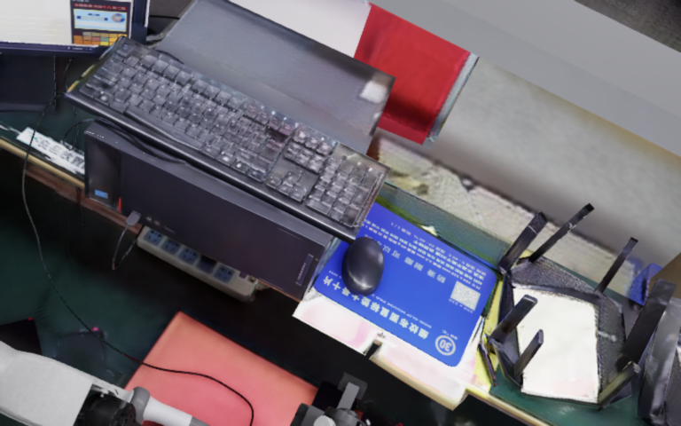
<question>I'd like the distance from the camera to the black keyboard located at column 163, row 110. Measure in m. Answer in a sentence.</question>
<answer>Relative to the camera, the black keyboard located at column 163, row 110 sits at a depth of 1.09 m.</answer>
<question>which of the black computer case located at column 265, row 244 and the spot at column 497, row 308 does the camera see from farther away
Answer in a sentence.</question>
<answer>Given the black computer case located at column 265, row 244 and the spot at column 497, row 308, the farther one from the lens is the spot at column 497, row 308.</answer>
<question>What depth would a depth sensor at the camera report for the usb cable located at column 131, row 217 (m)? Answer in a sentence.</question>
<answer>The range from the camera to the usb cable located at column 131, row 217 is 1.15 m.</answer>
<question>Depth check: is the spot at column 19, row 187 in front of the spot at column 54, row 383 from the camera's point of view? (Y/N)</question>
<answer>N.</answer>
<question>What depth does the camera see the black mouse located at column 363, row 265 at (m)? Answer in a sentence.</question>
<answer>The depth of the black mouse located at column 363, row 265 is 1.20 m.</answer>
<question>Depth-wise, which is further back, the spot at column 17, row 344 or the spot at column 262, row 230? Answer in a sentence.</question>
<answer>Of the spot at column 17, row 344 and the spot at column 262, row 230, the camera is farther from the spot at column 17, row 344.</answer>
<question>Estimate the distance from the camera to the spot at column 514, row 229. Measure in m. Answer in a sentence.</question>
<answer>Measured from the camera, the spot at column 514, row 229 is 2.96 m away.</answer>
